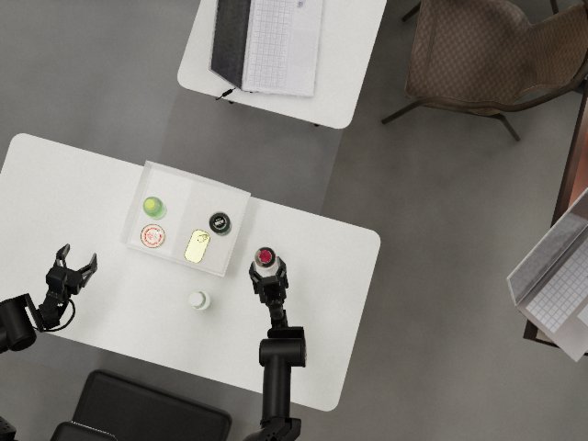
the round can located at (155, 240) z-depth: 2.59 meters
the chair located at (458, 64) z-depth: 3.09 meters
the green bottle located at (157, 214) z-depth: 2.52 meters
